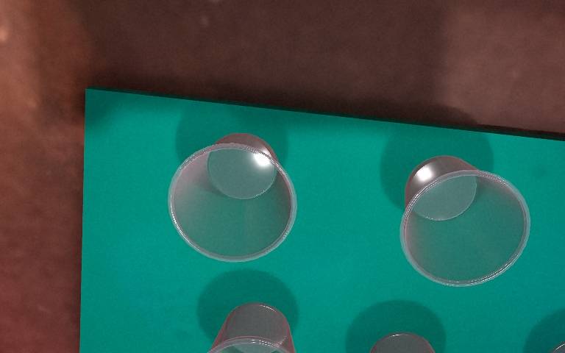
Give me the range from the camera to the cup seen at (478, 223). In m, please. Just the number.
0.223
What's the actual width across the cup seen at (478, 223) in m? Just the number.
0.040
